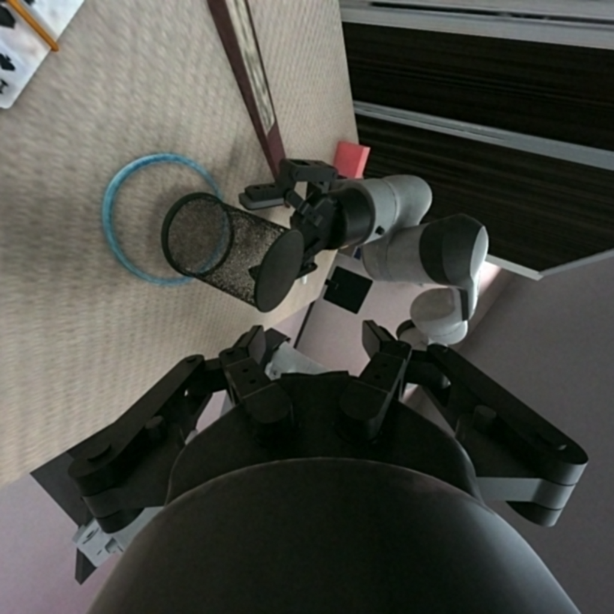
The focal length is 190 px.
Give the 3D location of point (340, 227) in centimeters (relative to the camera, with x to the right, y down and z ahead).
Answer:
(4.3, -10.1, 24.2)

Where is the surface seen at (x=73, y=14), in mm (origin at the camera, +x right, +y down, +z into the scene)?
(-117, -146, 95)

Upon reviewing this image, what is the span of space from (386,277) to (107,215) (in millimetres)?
359

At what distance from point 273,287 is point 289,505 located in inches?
6.47

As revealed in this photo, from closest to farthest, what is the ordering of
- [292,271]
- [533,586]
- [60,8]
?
1. [533,586]
2. [60,8]
3. [292,271]

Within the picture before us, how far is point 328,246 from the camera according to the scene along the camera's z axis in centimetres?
28.0

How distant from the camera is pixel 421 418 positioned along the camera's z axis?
0.061 metres

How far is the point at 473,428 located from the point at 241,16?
324mm

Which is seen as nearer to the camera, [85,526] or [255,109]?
[255,109]

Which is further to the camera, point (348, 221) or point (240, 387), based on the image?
point (348, 221)

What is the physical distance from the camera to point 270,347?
72.8 centimetres

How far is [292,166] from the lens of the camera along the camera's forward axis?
17.1 centimetres

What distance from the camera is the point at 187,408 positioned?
0.085m

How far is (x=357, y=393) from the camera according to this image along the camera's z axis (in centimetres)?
6.1

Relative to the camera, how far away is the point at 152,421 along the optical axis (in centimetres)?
6.4

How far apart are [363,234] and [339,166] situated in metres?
0.341

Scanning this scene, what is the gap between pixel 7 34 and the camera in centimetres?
8.4
